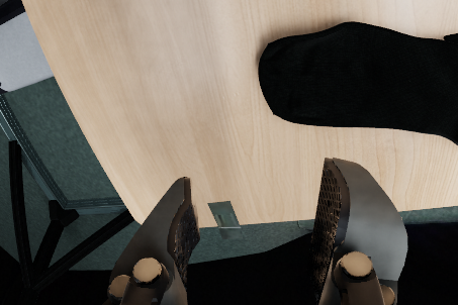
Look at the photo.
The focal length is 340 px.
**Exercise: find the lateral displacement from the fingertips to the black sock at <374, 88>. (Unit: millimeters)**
73 millimeters to the right, approximately.

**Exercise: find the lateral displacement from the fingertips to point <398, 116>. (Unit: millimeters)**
96 millimeters to the right, approximately.

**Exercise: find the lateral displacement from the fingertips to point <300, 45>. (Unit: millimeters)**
22 millimeters to the right, approximately.

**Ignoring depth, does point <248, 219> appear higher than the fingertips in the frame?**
No.

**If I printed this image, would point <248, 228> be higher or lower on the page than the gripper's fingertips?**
Point <248, 228> is lower in the image.

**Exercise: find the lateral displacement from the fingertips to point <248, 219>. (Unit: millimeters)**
19 millimeters to the left, approximately.

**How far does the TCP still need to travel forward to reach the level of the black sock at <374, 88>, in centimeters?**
Around 10.4 centimeters to go.

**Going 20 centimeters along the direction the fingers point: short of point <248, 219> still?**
No.

